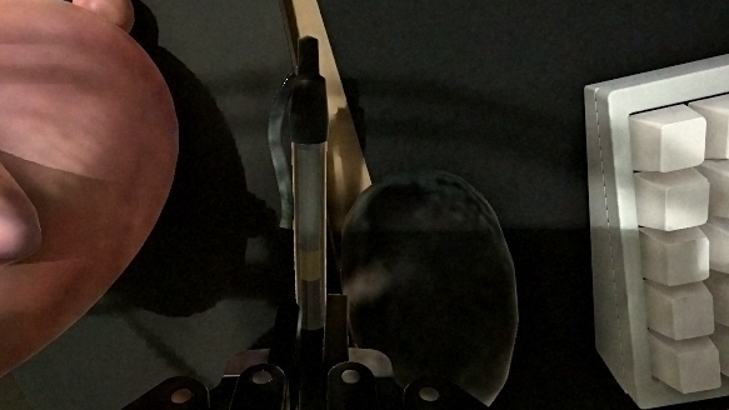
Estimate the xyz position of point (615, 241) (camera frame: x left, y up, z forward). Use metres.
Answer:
(-0.086, -0.013, 0.173)

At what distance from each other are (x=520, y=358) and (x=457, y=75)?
0.411 feet

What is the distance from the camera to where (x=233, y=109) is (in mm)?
162

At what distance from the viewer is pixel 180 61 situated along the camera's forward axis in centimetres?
15.6

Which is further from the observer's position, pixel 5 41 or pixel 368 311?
pixel 368 311

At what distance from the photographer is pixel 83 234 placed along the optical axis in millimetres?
99

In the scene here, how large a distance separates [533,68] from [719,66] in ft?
0.174

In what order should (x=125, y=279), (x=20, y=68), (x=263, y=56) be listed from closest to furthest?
(x=20, y=68), (x=263, y=56), (x=125, y=279)

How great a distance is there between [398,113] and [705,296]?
117 millimetres

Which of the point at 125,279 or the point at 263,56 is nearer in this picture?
the point at 263,56

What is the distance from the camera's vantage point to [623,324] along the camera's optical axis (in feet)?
0.592

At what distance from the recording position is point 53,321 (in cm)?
9.9

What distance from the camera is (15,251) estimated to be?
0.074 meters

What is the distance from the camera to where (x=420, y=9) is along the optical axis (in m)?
0.164

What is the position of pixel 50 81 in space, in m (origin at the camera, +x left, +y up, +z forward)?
(0.066, 0.026, 0.099)

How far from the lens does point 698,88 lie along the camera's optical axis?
0.517ft

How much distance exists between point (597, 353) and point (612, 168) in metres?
0.094
